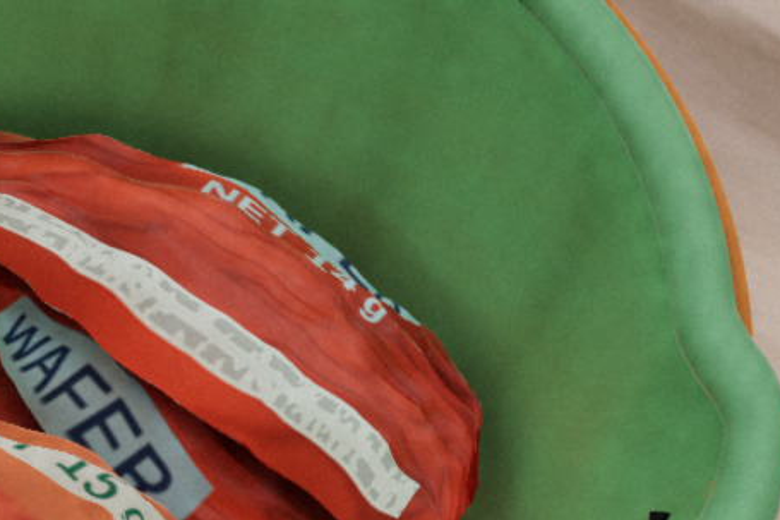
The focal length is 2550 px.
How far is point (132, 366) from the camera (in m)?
0.354
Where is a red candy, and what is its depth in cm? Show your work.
Location: (117, 258)
Opposite edges: (150, 382), (279, 207)
Size in the image = √((279 - 150)² + (382 - 207)²) = 217 px
Actual size ≈ 3.1 cm
Depth = focal length × actual size / size in the image = 2550 × 3.1 / 217 = 36.4 cm
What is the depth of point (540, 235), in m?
0.344
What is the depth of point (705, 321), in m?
0.303
